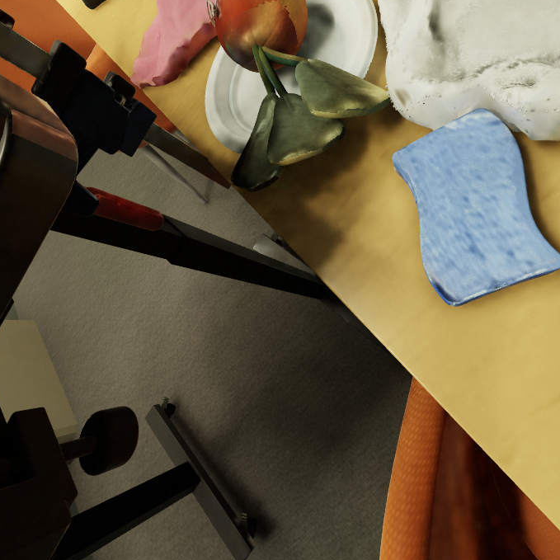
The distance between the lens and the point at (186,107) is 13.4 inches.
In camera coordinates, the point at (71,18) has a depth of 41.5 inches.
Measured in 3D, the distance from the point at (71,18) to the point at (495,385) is 58.7 inches.
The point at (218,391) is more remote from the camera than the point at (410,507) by 38.4 inches.
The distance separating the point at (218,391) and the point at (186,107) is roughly 41.7 inches.
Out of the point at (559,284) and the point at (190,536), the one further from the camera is the point at (190,536).
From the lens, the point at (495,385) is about 6.1 inches away.
